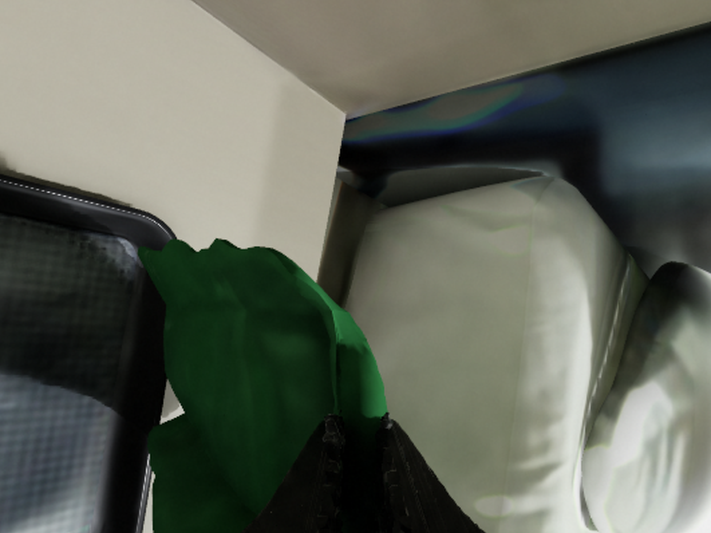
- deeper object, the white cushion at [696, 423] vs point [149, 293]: the white cushion at [696, 423]
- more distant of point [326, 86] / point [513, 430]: point [326, 86]
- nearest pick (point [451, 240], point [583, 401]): point [583, 401]
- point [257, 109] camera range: 0.34 m
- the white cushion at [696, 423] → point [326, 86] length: 0.40 m
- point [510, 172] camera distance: 0.39 m
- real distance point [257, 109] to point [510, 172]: 0.21 m
